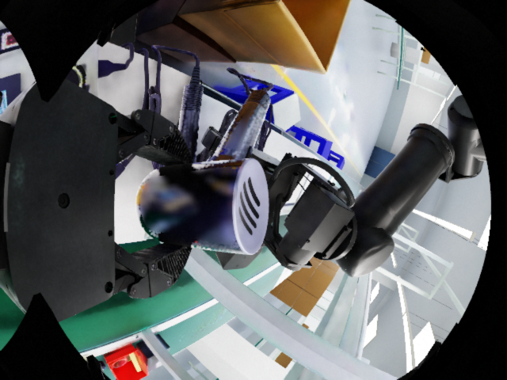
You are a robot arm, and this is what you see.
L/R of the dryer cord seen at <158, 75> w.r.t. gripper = Left.
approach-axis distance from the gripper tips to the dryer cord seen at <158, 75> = 3.3 cm.
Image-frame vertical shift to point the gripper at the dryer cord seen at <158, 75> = Up.
